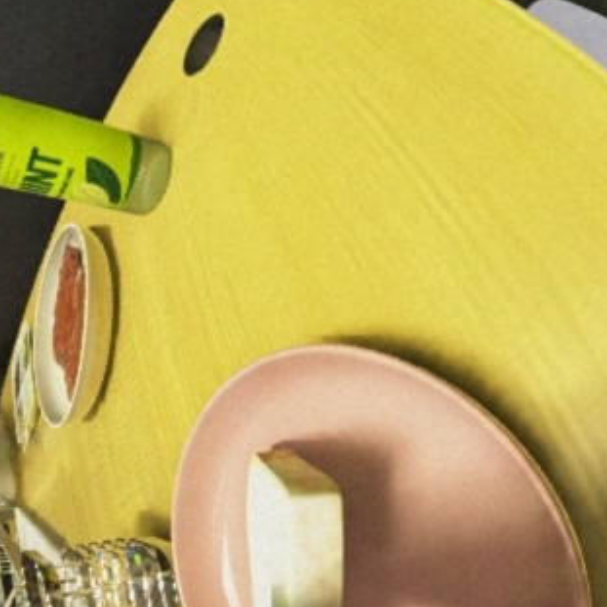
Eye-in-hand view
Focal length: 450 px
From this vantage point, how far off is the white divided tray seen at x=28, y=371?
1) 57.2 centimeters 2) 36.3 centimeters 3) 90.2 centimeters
1
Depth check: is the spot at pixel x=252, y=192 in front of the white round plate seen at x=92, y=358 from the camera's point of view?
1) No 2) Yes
2
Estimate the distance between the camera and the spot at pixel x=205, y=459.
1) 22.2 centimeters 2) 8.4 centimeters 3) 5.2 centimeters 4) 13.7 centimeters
1
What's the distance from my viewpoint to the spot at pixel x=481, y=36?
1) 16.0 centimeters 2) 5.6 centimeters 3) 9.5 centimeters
1
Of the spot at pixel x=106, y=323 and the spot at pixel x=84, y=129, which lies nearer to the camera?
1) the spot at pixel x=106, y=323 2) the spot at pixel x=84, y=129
2
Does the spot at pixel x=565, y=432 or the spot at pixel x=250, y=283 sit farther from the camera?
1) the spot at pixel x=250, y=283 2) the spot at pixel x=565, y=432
1
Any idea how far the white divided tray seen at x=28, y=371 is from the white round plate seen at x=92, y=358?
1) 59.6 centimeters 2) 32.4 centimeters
2
